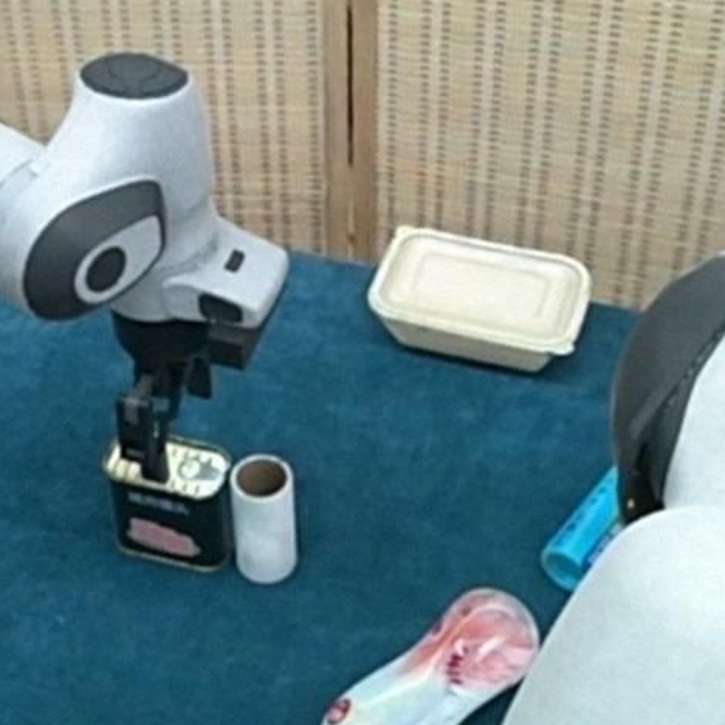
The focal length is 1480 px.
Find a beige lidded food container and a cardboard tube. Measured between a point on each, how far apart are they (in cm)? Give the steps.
Beige lidded food container: pixel (508, 355), depth: about 130.8 cm
Cardboard tube: pixel (253, 513), depth: about 112.0 cm
Difference in the image plane: about 25.9 cm
Depth difference = 130.8 - 112.0 = 18.8 cm
Distance = sqrt(difference in the image plane^2 + depth difference^2) = sqrt(25.9^2 + 18.8^2) = 32.0 cm
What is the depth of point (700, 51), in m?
1.610
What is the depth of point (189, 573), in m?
1.182
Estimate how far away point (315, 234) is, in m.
1.971
